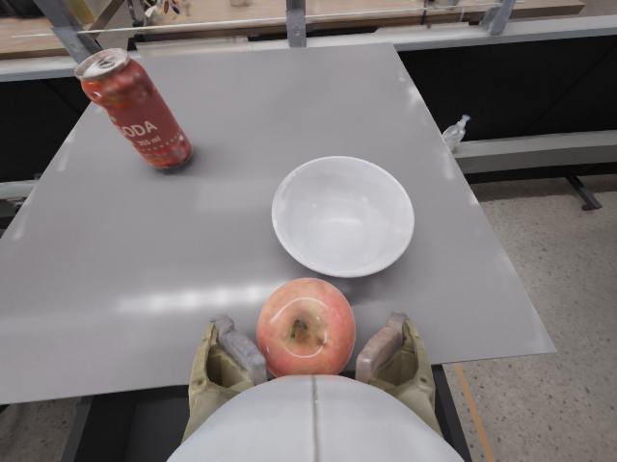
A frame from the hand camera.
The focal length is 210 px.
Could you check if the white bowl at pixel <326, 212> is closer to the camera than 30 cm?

yes

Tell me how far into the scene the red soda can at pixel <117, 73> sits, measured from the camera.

roughly 20.0 cm

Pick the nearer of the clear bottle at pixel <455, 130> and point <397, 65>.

point <397, 65>

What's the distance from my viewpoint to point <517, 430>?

roughly 83.4 cm

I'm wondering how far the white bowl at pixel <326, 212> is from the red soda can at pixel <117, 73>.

roughly 25.0 cm

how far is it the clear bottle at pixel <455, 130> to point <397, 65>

roughly 61.4 cm

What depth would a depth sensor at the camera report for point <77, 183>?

roughly 29.1 cm

